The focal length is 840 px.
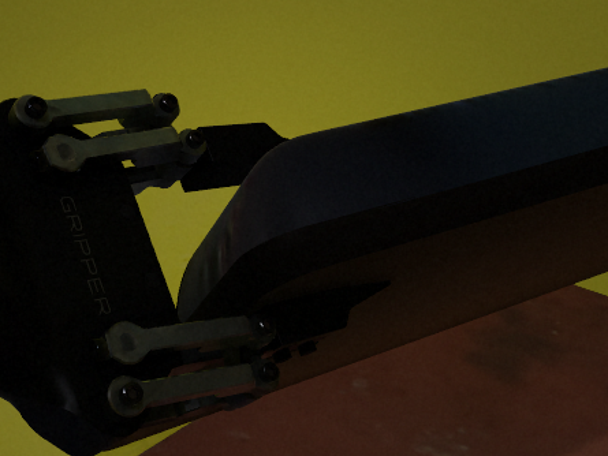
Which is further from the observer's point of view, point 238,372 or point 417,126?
point 417,126

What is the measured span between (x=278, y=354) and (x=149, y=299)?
0.048 metres

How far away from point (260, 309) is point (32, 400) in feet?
0.237

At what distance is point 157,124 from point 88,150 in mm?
36

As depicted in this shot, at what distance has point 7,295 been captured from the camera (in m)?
0.188

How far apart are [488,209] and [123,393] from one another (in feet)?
0.387

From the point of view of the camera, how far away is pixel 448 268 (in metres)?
0.316

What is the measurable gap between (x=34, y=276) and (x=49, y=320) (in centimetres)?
1.1

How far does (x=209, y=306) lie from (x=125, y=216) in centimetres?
4.6

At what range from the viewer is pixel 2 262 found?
0.632 feet

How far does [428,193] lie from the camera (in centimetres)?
23.9

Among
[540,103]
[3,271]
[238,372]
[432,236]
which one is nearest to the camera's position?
[3,271]

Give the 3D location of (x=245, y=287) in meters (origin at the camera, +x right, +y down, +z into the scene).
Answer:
(-0.016, 0.016, 0.230)

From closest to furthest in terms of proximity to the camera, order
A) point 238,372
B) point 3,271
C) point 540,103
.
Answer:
point 3,271 < point 238,372 < point 540,103

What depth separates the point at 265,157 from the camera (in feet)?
0.803

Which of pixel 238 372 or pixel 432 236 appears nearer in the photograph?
pixel 238 372

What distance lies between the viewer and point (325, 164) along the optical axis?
0.237 meters

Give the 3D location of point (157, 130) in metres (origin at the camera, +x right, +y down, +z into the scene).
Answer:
(-0.041, -0.027, 0.235)

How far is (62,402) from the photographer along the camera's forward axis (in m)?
0.194

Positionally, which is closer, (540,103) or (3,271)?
(3,271)

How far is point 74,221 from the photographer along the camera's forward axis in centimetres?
21.5

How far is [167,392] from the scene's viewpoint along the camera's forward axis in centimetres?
20.2

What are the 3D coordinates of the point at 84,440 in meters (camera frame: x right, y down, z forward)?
(-0.053, 0.051, 0.203)
